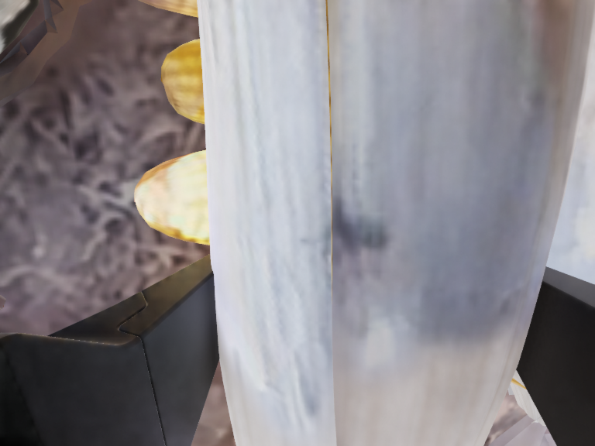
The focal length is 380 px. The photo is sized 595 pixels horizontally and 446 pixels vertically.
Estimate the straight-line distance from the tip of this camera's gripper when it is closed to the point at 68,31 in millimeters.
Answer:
155

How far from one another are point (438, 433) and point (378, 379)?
19 millimetres

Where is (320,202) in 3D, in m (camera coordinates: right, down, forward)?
(0.004, -0.003, 0.063)

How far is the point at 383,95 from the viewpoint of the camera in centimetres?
5.4

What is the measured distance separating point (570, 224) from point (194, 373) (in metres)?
0.105

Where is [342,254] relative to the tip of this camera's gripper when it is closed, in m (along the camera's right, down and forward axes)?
(-0.008, -0.007, -0.046)

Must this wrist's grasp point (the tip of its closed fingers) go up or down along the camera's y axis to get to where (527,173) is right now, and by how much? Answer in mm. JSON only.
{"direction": "up", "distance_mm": 20}

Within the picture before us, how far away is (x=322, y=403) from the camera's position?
2.88 inches

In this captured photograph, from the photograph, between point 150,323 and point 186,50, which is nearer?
point 150,323

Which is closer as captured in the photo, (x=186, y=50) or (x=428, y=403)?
(x=428, y=403)

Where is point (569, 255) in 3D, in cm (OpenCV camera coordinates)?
(7.7, 0.9, 10.8)

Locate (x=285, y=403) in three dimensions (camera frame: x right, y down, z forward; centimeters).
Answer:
(-0.2, 3.6, 7.7)

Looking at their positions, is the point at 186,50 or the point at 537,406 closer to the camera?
the point at 537,406

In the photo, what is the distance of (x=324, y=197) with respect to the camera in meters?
0.062

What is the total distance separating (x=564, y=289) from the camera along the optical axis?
0.075 meters

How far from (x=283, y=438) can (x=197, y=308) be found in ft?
0.107

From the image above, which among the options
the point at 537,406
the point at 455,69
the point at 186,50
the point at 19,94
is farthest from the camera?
the point at 19,94

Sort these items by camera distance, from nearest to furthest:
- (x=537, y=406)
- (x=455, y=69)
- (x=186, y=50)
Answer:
(x=455, y=69)
(x=537, y=406)
(x=186, y=50)

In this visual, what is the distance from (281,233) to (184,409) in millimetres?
41

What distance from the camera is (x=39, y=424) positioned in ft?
0.134

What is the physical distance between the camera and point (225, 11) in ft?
0.209

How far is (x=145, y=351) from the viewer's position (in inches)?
2.39

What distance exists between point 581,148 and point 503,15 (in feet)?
0.221

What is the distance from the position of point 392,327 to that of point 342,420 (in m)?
0.024

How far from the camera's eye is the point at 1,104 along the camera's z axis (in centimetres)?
17.0

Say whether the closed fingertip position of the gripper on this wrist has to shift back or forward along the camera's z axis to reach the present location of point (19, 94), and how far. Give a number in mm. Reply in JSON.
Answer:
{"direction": "forward", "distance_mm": 62}

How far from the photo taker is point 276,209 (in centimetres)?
6.6
